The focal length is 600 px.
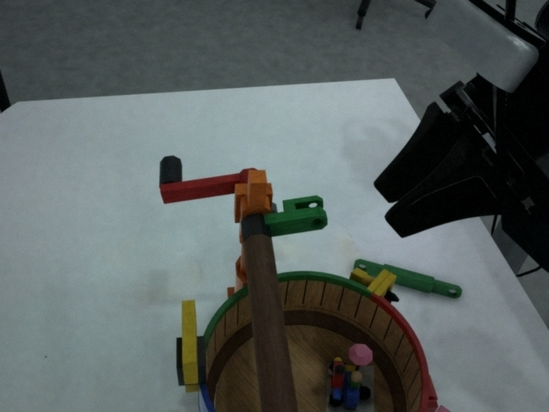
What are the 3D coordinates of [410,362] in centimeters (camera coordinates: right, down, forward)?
(12.0, 13.8, 52.7)

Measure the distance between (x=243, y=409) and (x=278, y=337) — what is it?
0.505 ft

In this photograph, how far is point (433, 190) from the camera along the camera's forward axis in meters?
0.374

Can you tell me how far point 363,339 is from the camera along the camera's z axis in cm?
58.6

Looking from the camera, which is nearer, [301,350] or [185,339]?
[185,339]

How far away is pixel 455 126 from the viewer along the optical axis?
41.3 cm

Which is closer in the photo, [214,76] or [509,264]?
[509,264]

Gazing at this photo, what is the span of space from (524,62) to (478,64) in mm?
23

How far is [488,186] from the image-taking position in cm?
36.2

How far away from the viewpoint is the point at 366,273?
0.581 metres

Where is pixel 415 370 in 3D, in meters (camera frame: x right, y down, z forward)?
(0.122, 0.142, 0.514)

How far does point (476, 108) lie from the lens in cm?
37.5

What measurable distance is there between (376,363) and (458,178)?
0.272 m

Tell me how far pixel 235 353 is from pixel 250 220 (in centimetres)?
15.1

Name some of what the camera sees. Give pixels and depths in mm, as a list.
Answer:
- sign (197, 373): 434 mm
- red crank handle (189, 189): 541 mm
- long brown bar (267, 301): 441 mm
- green-rimmed curved panel (346, 290): 563 mm
- red curved panel (398, 332): 538 mm
- orange forked block (261, 200): 496 mm

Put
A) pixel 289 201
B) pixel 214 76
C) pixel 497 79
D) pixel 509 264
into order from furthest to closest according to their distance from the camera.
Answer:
pixel 214 76, pixel 509 264, pixel 289 201, pixel 497 79

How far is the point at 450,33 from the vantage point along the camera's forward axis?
0.344m

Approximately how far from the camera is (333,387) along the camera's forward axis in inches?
21.30
